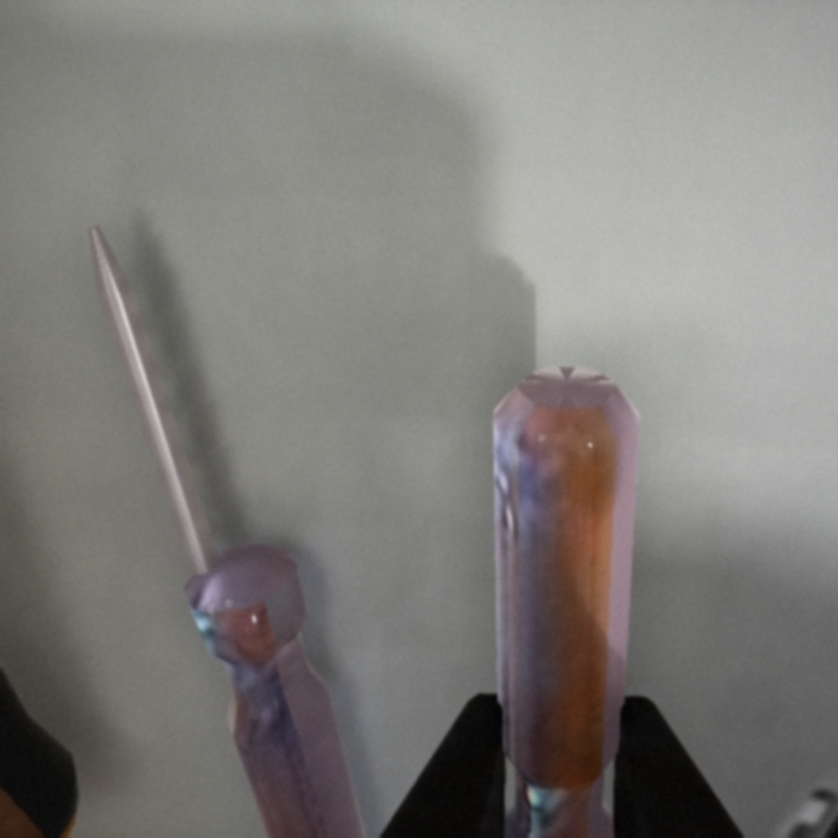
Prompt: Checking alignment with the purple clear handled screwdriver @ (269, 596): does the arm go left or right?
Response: Hmm, left.

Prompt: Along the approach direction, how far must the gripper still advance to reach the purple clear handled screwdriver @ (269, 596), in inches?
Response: Approximately 0.3 inches.

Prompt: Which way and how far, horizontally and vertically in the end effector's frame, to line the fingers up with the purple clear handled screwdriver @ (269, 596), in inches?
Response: Shift 1.2 inches left and 0.5 inches up.

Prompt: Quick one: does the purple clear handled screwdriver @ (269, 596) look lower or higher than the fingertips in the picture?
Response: The purple clear handled screwdriver @ (269, 596) is higher in the picture.

